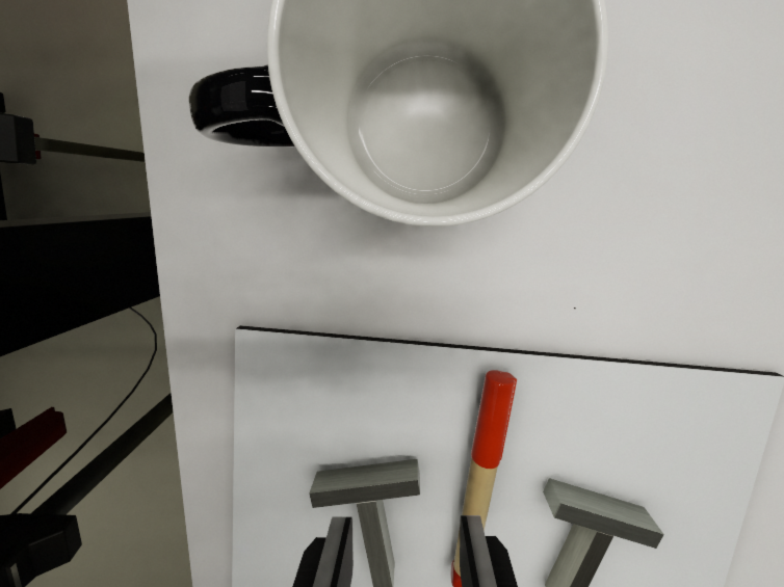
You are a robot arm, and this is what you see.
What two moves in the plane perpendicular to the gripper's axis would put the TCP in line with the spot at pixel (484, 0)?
right 2.7 centimeters; up 18.3 centimeters
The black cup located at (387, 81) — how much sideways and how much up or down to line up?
left 1.0 centimeters; up 17.5 centimeters
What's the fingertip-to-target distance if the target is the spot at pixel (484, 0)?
around 18.6 centimeters
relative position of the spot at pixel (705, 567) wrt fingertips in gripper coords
right 17.9 centimeters; down 10.1 centimeters; forward 8.4 centimeters
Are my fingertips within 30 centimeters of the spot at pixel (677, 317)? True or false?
true
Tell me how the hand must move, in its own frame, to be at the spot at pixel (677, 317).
right 14.8 centimeters; up 5.5 centimeters; forward 7.9 centimeters
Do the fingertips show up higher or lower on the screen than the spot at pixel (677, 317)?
lower
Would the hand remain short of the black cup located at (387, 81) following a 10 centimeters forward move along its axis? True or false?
false
